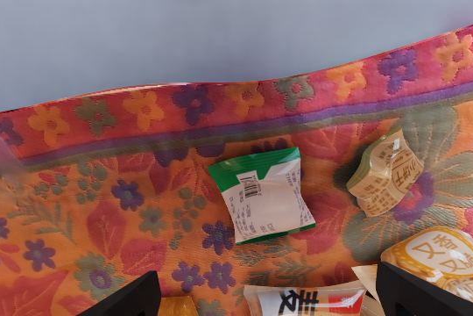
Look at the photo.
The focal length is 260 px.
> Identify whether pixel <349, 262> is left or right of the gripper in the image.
I'm going with right.
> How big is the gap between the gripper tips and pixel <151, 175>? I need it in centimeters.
14.6 cm in a straight line.
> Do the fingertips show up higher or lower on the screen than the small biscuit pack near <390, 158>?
The fingertips are lower in the image.
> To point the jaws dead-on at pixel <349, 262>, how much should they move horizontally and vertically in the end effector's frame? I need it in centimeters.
Move 8.3 cm right and 8.2 cm down.
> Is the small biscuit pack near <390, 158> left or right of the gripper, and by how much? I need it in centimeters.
It's 8.7 cm right.
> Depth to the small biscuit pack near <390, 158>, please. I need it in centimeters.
Looks like 17.6 cm.
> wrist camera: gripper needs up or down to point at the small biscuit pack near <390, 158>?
Up, as the camera sees it.
